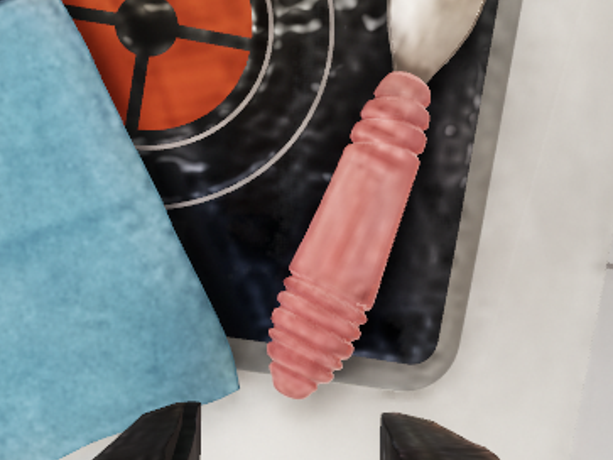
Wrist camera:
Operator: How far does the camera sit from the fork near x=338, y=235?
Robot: about 0.172 m
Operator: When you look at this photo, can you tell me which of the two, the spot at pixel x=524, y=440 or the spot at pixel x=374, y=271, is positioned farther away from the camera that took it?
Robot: the spot at pixel x=524, y=440
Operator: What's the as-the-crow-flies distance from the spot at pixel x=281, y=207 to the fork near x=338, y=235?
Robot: about 0.022 m
